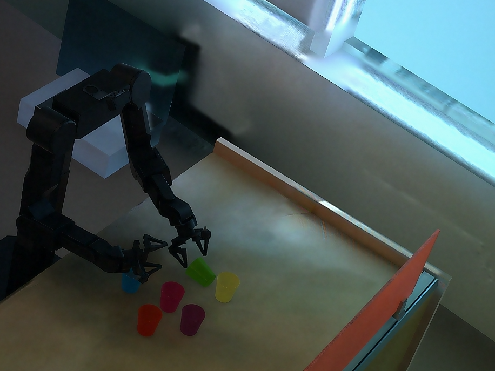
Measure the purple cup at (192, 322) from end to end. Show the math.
Physical size ≈ 10.2 cm
Edge pixels: (191, 335), (194, 304)
Apparent size = sqrt((194 - 191)^2 + (335 - 304)^2) = 31 px
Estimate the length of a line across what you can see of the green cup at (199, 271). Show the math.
Physical size ≈ 10.2 cm
Edge pixels: (191, 263), (211, 283)
Apparent size = sqrt((211 - 191)^2 + (283 - 263)^2) = 28 px
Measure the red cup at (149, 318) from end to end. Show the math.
Physical size ≈ 10.2 cm
Edge pixels: (148, 336), (151, 304)
Apparent size = sqrt((151 - 148)^2 + (336 - 304)^2) = 32 px
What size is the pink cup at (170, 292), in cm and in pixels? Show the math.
Physical size ≈ 10.3 cm
Edge pixels: (162, 310), (176, 282)
Apparent size = sqrt((176 - 162)^2 + (310 - 282)^2) = 31 px
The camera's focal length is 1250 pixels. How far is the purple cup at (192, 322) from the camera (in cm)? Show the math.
Distance = focal length * physical size / apparent size = 1250 * 10.2 / 31 = 411.3 cm
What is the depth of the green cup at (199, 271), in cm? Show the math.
Distance = focal length * physical size / apparent size = 1250 * 10.2 / 28 = 455.4 cm
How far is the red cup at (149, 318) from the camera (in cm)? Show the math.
Distance = focal length * physical size / apparent size = 1250 * 10.2 / 32 = 398.4 cm
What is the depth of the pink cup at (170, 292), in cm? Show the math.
Distance = focal length * physical size / apparent size = 1250 * 10.3 / 31 = 415.3 cm
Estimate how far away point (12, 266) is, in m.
4.501
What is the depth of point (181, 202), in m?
4.227
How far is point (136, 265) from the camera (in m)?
3.979
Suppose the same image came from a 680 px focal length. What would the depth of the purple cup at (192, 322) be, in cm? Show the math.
Distance = focal length * physical size / apparent size = 680 * 10.2 / 31 = 223.7 cm
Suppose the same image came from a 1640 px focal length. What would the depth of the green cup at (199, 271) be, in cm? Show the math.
Distance = focal length * physical size / apparent size = 1640 * 10.2 / 28 = 597.4 cm
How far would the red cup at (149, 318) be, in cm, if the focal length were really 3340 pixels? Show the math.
Distance = focal length * physical size / apparent size = 3340 * 10.2 / 32 = 1064.6 cm
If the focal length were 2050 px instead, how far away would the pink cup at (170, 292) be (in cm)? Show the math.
Distance = focal length * physical size / apparent size = 2050 * 10.3 / 31 = 681.1 cm
